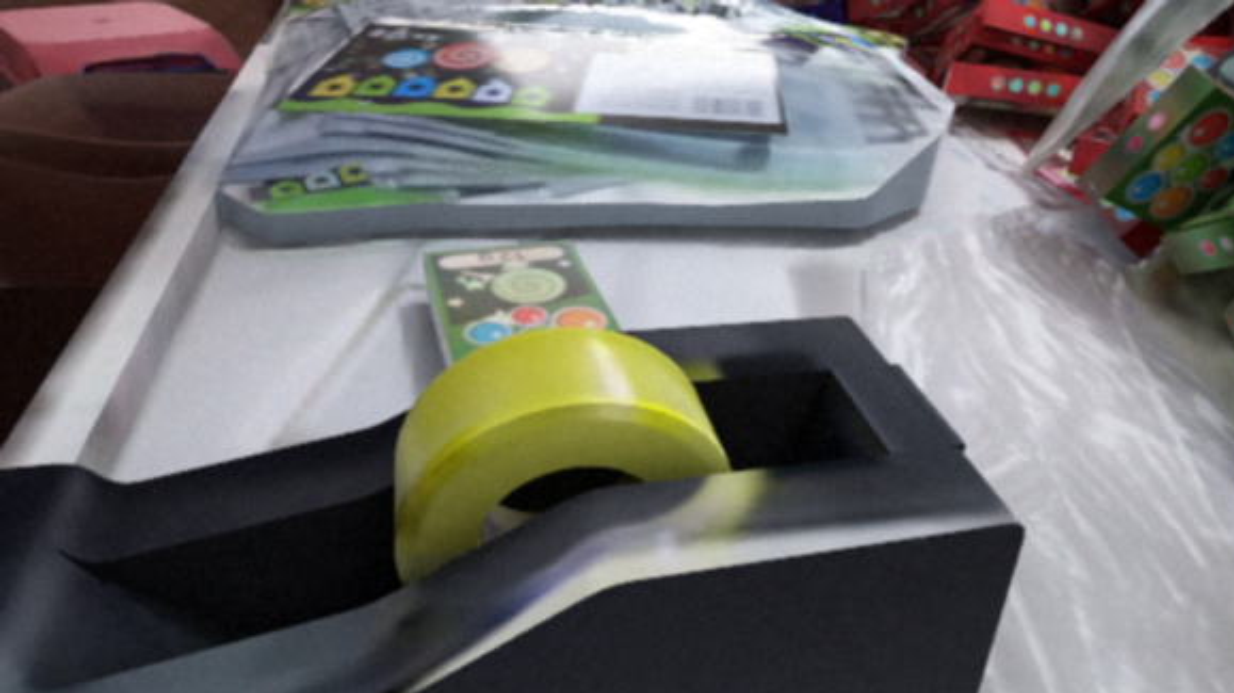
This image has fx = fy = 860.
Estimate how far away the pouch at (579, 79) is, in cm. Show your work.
True size ~ 19.0 cm
Edges: (320, 67), (779, 89)
Apparent size = sqrt((779 - 320)**2 + (89 - 67)**2) = 460 px
Distance from the camera = focal length * true size / apparent size = 860 * 19.0 / 460 = 35.5 cm
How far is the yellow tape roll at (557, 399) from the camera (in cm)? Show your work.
True size ~ 4.1 cm
Edges: (394, 482), (688, 381)
Apparent size = sqrt((688 - 394)**2 + (482 - 381)**2) = 311 px
Distance from the camera = focal length * true size / apparent size = 860 * 4.1 / 311 = 11.3 cm
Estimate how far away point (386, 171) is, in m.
0.308
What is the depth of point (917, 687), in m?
0.127
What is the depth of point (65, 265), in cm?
87.3
